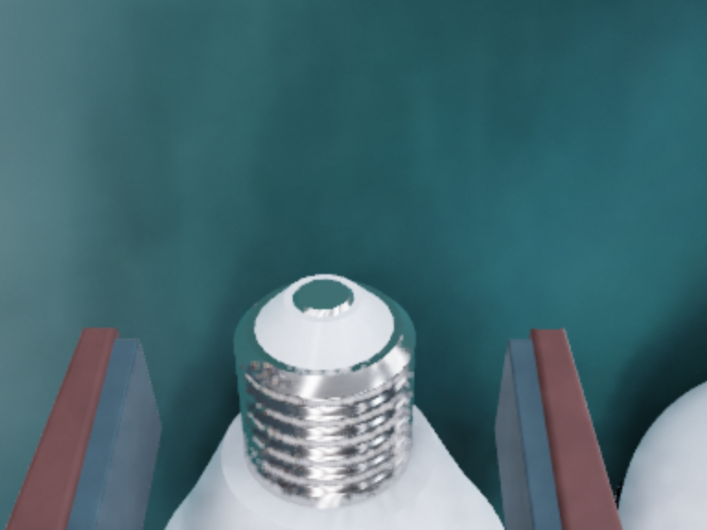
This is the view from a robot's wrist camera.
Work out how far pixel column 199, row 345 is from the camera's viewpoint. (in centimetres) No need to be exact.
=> Approx. 17 centimeters
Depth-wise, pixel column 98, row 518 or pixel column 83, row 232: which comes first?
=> Pixel column 98, row 518
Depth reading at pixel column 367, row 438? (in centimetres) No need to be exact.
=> Approx. 13 centimeters
